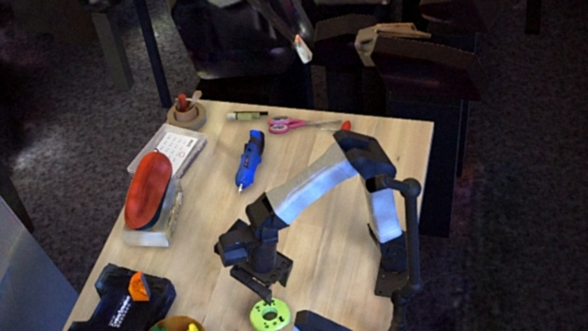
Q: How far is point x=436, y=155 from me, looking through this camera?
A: Its depth is about 2.69 m.
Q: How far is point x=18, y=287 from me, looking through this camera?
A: Its depth is about 2.55 m.
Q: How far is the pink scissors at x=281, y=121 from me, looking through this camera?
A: Its depth is about 2.24 m.
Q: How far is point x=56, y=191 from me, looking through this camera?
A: Its depth is about 3.34 m.
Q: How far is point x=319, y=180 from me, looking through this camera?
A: Its depth is about 1.55 m.
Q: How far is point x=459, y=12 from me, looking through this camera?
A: Its depth is about 2.59 m.
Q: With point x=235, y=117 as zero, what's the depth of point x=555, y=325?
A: 0.42 m behind.
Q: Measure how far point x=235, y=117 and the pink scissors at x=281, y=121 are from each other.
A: About 0.14 m.
